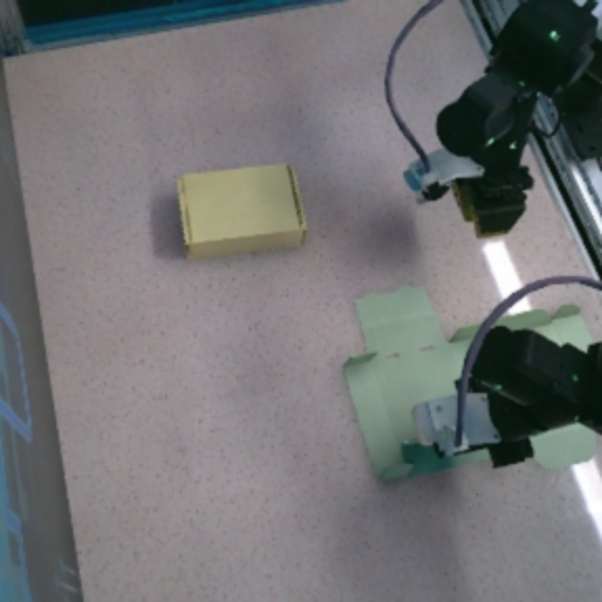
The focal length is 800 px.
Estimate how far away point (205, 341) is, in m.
1.00
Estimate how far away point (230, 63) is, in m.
1.18
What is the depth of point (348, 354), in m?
1.00
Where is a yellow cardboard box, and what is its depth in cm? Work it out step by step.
Location: (270, 216)
Endpoints: (181, 218), (300, 202)
Span in the image = √((300 − 181)² + (218 − 202)²) = 120 px
Physical span ≈ 15.5 cm
Depth = focal length × physical span ÷ span in the image = 800 × 15.5 ÷ 120 = 103.3 cm
